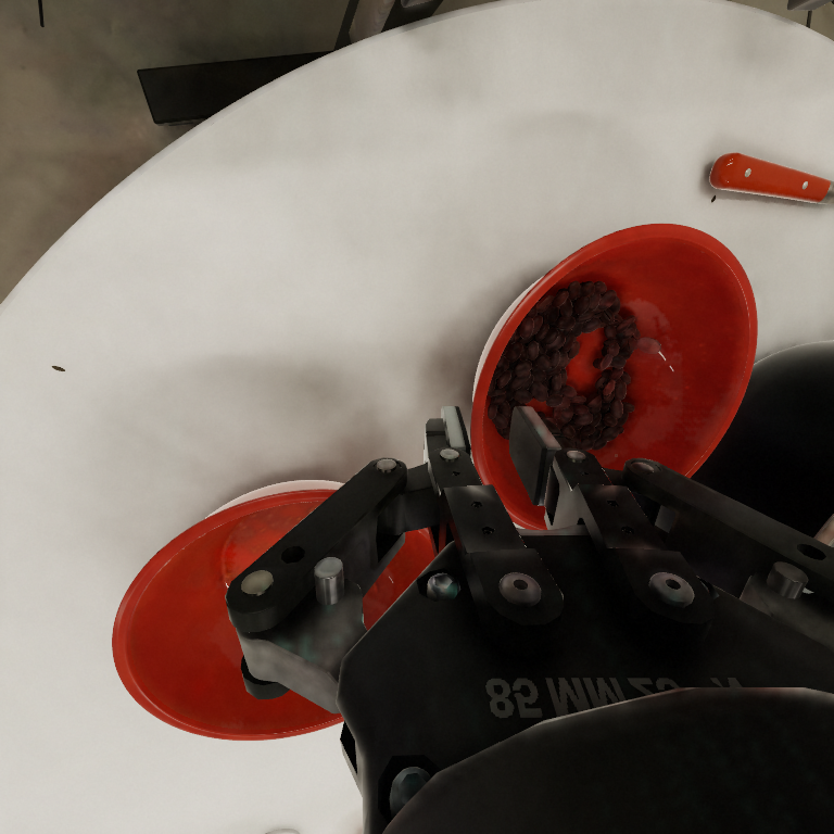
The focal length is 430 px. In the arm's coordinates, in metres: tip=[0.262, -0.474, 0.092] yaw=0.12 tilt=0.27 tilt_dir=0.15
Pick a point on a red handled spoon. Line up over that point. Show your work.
Red handled spoon: pixel (774, 178)
Where the gripper would land: (426, 369)
Error right in the picture ≈ 0.194 m
Error up in the picture ≈ 0.097 m
Picture right, in the arm's axes = (cos(yaw), sin(yaw)) = (cos(0.12), sin(0.12)) = (0.993, 0.120)
Picture up, in the arm's axes = (-sin(yaw), cos(yaw)) = (-0.120, 0.993)
Move = error right · picture right + error up · picture up = 0.194 · (0.993, 0.120) + 0.097 · (-0.120, 0.993) = (0.181, 0.120) m
Target = tip + move = (0.262, -0.474) + (0.181, 0.120) = (0.443, -0.354) m
Distance to move = √(0.181² + 0.120²) = 0.217 m
Lined up before the move (within 0.02 m)? 0.217 ≥ 0.02, so no
